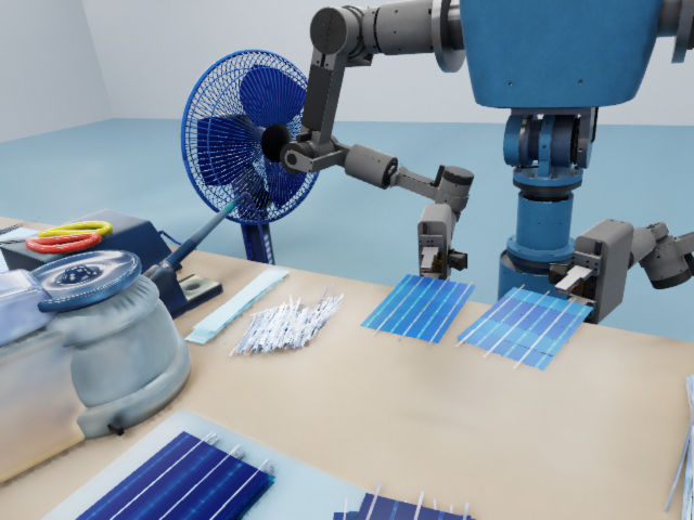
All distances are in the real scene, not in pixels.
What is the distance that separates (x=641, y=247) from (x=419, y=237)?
0.34 meters

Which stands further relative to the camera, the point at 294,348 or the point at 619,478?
the point at 294,348

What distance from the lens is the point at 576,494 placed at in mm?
412

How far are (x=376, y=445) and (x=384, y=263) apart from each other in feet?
6.86

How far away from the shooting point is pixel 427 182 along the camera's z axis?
1022 mm

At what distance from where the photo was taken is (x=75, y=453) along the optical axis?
505 millimetres

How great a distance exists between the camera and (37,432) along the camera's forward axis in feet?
1.59

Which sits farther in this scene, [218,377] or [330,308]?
[330,308]

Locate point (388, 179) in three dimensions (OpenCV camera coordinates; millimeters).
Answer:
(87, -168, 1054)

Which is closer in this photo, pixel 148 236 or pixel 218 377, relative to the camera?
pixel 218 377

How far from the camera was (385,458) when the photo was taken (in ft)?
1.52

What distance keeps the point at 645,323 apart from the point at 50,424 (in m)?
1.98

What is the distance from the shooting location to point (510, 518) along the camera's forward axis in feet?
1.31

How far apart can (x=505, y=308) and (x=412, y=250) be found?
2.00 metres

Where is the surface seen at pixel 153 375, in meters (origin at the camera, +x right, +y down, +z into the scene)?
(-0.206, 0.123, 0.540)

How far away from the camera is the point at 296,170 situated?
1.03 metres

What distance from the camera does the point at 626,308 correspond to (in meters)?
2.00

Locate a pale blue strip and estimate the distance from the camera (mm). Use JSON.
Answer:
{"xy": [219, 317], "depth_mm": 703}
